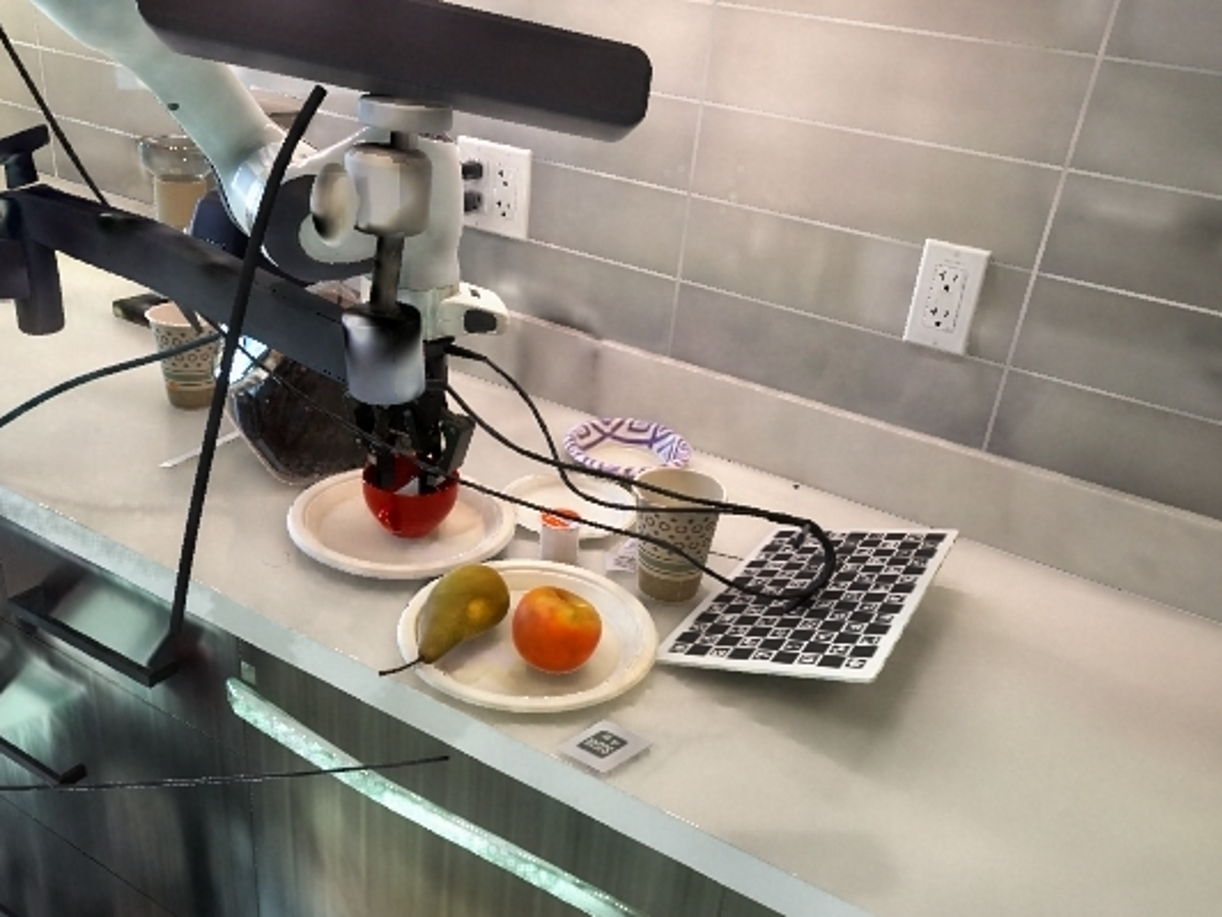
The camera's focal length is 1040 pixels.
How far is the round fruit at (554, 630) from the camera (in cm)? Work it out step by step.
True span ≈ 7.3 cm
Endpoints: (514, 610), (594, 650)
Span in the image = √((594 - 514)² + (650 - 610)²) = 89 px
Depth = focal length × true span / span in the image = 1040 × 7.3 / 89 = 85.3 cm
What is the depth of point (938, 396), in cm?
115.5
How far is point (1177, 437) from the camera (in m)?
1.048
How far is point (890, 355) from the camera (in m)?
1.166
